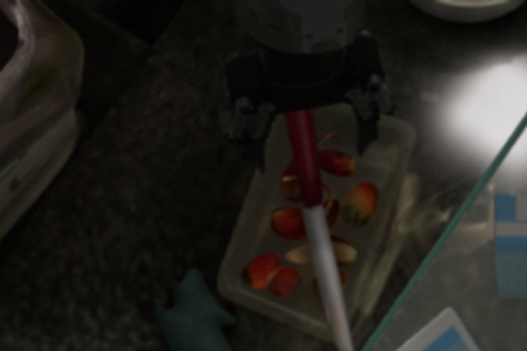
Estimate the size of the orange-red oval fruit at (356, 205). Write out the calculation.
Actual size ≈ 2.4 cm
Edge pixels: (341, 205), (378, 205)
Apparent size = 378 - 341 = 37 px
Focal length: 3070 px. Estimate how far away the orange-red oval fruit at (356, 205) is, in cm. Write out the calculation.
Distance from the camera = focal length × actual size / apparent size = 3070 × 2.4 / 37 = 199.1 cm
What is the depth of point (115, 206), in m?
1.966
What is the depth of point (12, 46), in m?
1.863
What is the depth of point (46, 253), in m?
1.957
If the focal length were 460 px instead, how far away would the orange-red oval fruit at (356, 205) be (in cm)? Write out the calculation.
Distance from the camera = focal length × actual size / apparent size = 460 × 2.4 / 37 = 29.8 cm
